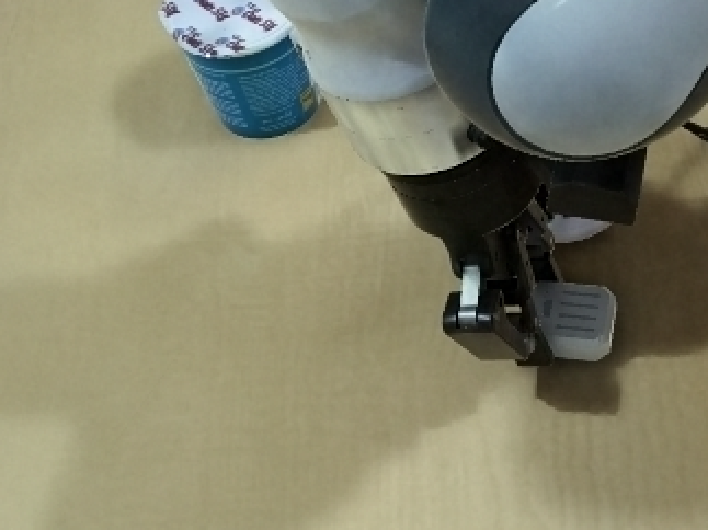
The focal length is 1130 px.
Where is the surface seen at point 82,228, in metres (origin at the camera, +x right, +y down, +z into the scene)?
(-0.172, -0.022, 0.777)

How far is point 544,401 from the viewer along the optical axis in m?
0.630

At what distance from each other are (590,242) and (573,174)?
234 millimetres

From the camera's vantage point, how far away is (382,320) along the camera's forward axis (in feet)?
2.252

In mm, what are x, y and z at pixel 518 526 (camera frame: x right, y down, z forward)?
(86, 139, 586)

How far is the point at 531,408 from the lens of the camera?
62.9 cm

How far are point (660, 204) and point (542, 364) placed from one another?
5.63 inches

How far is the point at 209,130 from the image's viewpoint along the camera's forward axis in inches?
32.03

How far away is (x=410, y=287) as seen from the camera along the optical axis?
0.698 metres

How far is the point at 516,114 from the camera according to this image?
365mm

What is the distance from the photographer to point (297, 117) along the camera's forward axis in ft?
2.595

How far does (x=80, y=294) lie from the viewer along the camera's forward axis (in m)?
0.742
